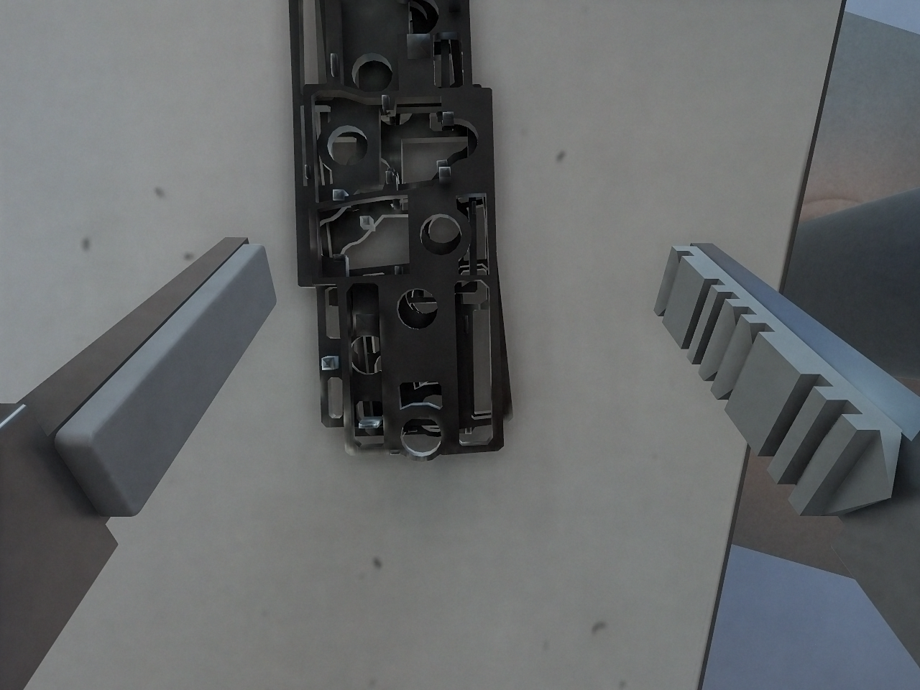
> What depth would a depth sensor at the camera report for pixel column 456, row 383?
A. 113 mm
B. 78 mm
A
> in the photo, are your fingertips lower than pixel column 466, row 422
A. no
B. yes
A
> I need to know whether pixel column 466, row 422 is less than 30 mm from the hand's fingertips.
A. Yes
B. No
B
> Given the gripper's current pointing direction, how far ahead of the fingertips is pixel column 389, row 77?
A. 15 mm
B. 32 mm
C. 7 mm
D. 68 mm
D
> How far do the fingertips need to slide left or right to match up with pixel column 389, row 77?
Left by 19 mm
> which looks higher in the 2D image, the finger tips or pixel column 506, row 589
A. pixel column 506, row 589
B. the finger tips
B
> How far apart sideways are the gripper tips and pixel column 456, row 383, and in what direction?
Left by 2 mm
